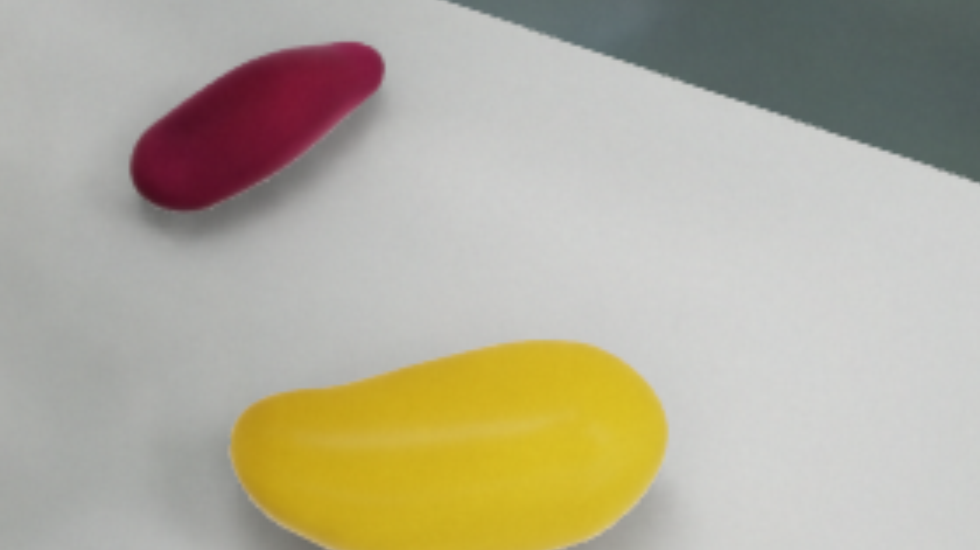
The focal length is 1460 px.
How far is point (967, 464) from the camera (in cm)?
51.8
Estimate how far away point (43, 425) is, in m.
0.471
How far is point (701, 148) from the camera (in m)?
0.608
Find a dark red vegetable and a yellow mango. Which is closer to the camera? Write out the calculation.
Dark red vegetable: at (239, 141), depth ≈ 52.6 cm
Yellow mango: at (344, 457), depth ≈ 42.6 cm
Compare the depths: 42.6 < 52.6
Answer: yellow mango
